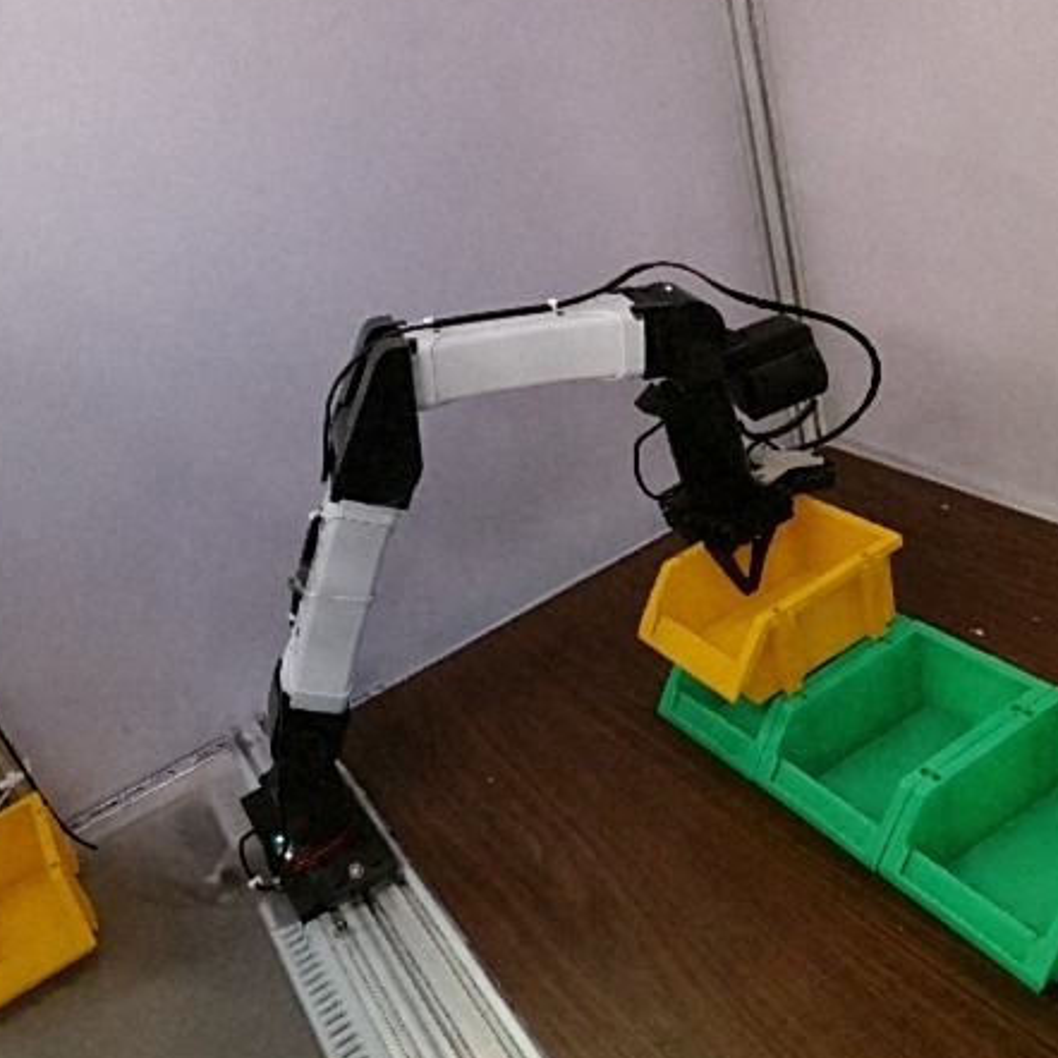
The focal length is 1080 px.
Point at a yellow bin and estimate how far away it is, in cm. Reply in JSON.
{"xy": [810, 599], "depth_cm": 81.4}
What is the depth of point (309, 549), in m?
0.860
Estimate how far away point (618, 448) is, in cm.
127.9
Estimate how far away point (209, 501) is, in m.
1.093
